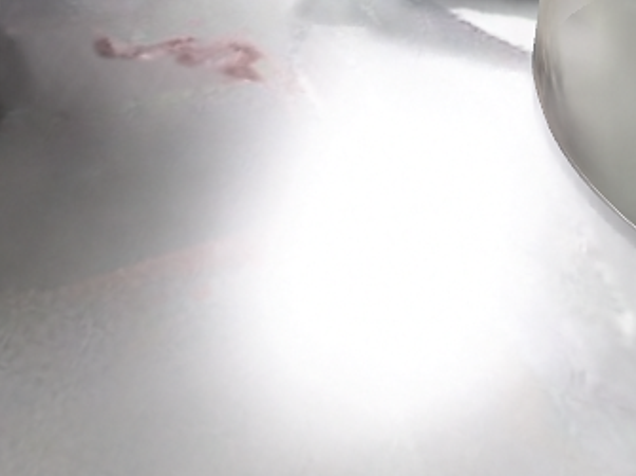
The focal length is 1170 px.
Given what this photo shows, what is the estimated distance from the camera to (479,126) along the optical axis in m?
0.284

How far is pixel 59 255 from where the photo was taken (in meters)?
0.231

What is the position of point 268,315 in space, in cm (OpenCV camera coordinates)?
(-1.0, 1.5, 22.8)

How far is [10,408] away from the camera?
0.661ft

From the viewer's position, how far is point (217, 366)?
0.217m

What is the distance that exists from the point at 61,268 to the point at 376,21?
123mm

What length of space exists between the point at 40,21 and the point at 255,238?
3.56 inches

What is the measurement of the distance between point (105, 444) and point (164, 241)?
0.052 meters

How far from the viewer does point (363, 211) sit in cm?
25.5

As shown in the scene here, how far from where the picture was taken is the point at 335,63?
29.4 cm

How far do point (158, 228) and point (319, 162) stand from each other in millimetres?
44

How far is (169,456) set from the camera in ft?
0.658

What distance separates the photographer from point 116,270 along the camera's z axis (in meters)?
0.230

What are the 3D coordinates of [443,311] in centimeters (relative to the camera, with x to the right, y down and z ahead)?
(2.4, 1.4, 23.7)

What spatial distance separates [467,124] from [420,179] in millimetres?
26

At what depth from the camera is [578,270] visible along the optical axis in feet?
0.827

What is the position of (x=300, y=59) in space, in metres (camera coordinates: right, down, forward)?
(-0.004, -0.044, 0.293)
